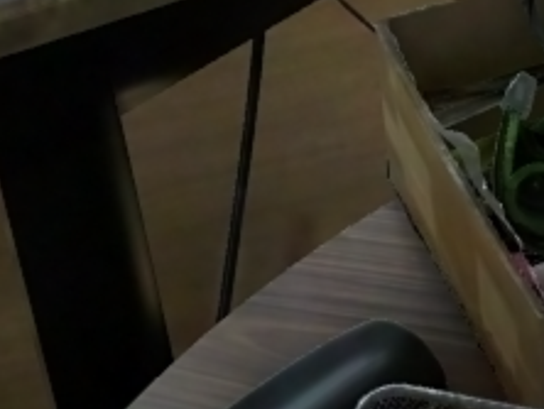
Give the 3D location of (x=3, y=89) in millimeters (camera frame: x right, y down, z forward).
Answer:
(-160, -69, 2343)

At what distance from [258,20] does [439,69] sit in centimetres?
53.1

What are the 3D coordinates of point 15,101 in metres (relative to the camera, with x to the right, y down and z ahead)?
(-0.154, -0.062, 2.353)

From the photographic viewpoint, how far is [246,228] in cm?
318.8

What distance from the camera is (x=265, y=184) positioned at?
10.570ft

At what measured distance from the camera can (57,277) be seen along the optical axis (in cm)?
246.3

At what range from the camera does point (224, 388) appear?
1818 mm

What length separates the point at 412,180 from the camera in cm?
183.3

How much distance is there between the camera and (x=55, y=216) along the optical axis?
242.6 cm

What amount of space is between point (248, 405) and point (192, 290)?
4.523 feet

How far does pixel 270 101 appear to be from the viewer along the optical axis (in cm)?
329.1

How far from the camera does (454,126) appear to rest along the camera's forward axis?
1880 mm
